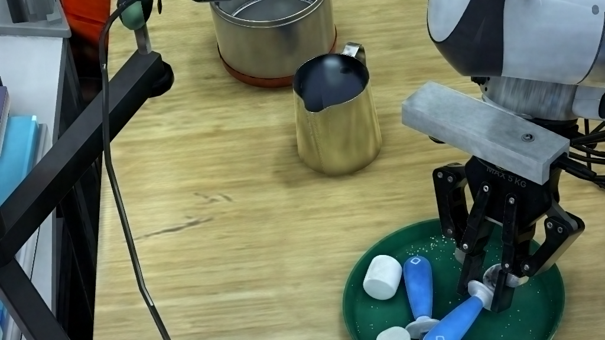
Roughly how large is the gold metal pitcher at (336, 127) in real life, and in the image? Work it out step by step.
Actual size ≈ 11.1 cm
Opposite edges: (322, 54), (345, 174)
Size in pixels = √((345 - 322)² + (174 - 54)²) = 122 px
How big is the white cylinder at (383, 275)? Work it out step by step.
Actual size ≈ 3.8 cm
Opposite edges: (376, 298), (390, 256)
Size in pixels = √((390 - 376)² + (298 - 256)²) = 44 px
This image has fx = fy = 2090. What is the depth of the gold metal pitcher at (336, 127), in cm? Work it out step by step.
Distance = focal length × actual size / size in pixels = 2090 × 11.1 / 122 = 190.2 cm
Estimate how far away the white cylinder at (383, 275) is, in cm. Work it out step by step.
Distance = focal length × actual size / size in pixels = 2090 × 3.8 / 44 = 180.5 cm
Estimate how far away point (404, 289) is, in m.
1.788
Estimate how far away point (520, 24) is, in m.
1.490
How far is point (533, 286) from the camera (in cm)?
177.4
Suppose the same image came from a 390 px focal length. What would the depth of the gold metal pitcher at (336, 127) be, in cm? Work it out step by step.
Distance = focal length × actual size / size in pixels = 390 × 11.1 / 122 = 35.5 cm
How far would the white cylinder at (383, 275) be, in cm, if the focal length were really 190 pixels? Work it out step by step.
Distance = focal length × actual size / size in pixels = 190 × 3.8 / 44 = 16.4 cm
